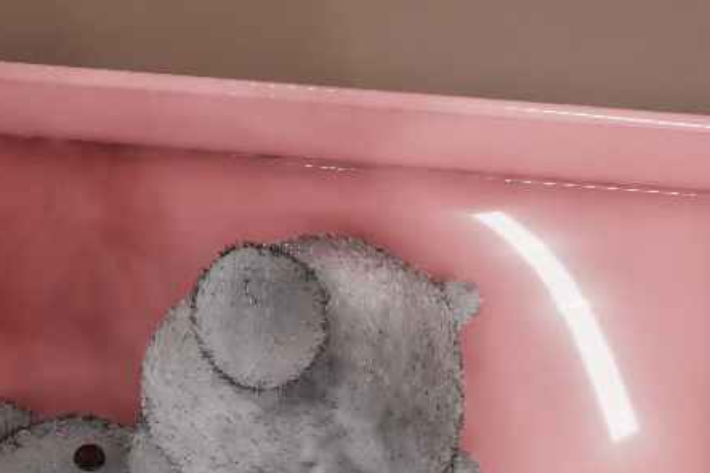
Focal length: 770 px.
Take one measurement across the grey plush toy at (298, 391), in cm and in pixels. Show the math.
True size ≈ 10.6 cm
Edges: (152, 336), (479, 461)
Apparent size = √((479 − 152)² + (461 − 336)²) = 350 px
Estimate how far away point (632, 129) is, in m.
0.167
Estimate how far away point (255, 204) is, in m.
0.267
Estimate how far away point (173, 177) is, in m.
0.270
